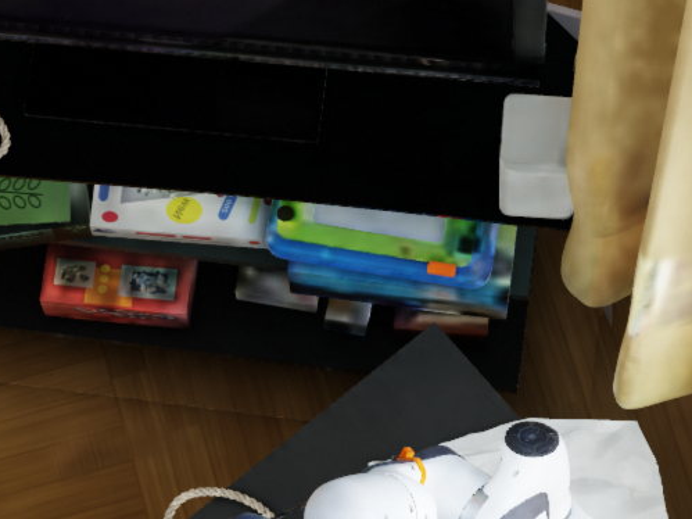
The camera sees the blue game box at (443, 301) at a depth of 431 centimetres.
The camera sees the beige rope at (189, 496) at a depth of 410 centimetres.
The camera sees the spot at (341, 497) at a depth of 346 centimetres.
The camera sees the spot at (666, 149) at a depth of 299 centimetres.
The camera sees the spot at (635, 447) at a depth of 411 centimetres.
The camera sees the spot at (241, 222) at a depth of 431 centimetres.
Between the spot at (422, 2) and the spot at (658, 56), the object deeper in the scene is the spot at (422, 2).
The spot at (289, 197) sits 415 centimetres from the camera.
